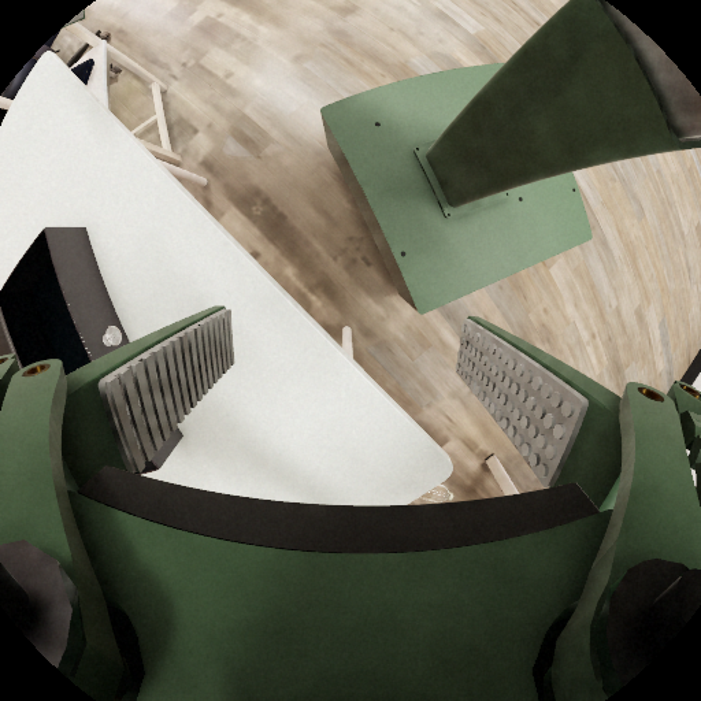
Input: Which is farther out, pixel column 232, row 271 or pixel column 598, row 332?
Output: Pixel column 598, row 332.
Input: which one closer to camera, pixel column 456, row 426 or pixel column 325, row 385?
Output: Pixel column 325, row 385.
Input: Say which is more distant from the camera: pixel column 362, row 229 or pixel column 512, row 100.
Output: Pixel column 362, row 229.
Input: Give me the range from the camera to pixel column 364, row 351. (Unit: centimeters)
Output: 104.1 centimeters.
Input: how far apart pixel column 456, row 426 and pixel column 232, row 271
(Unit: centimeters)
Output: 113.7 centimeters.
